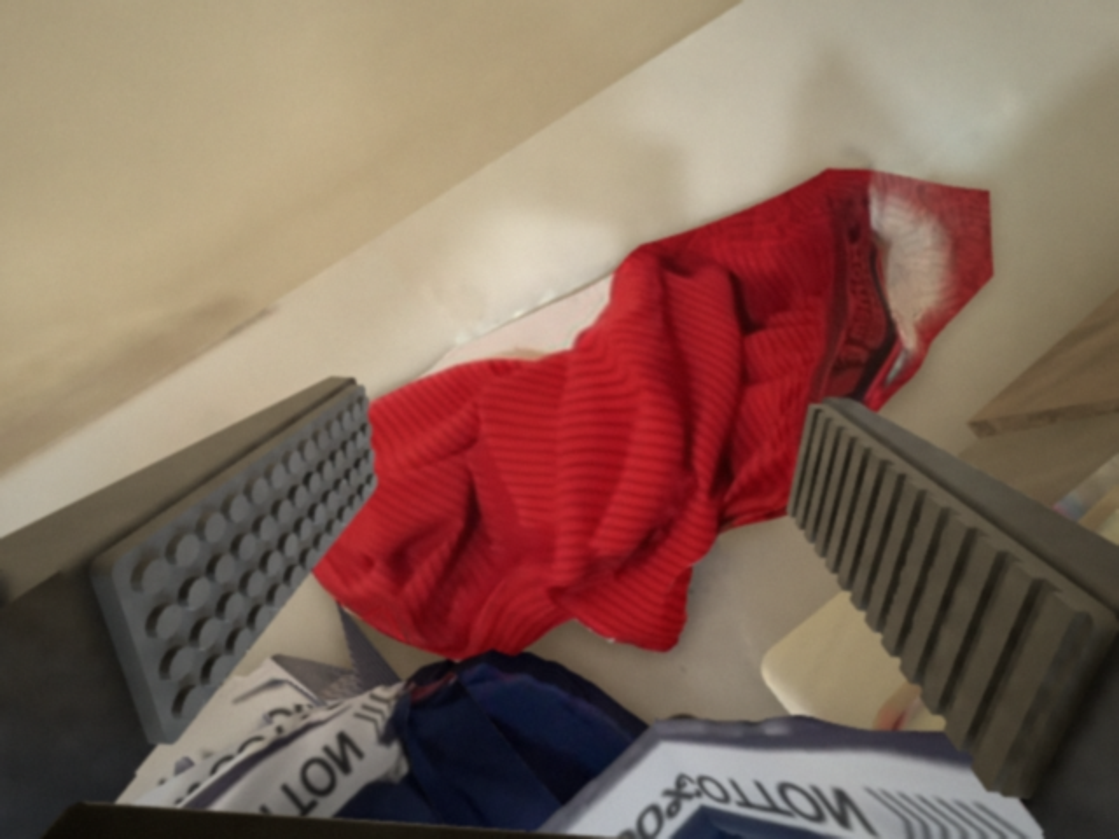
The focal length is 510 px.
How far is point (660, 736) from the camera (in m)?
0.178
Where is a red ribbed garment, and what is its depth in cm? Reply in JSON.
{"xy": [493, 478], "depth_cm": 21.1}
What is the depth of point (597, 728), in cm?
18.6
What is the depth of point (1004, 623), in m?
0.048
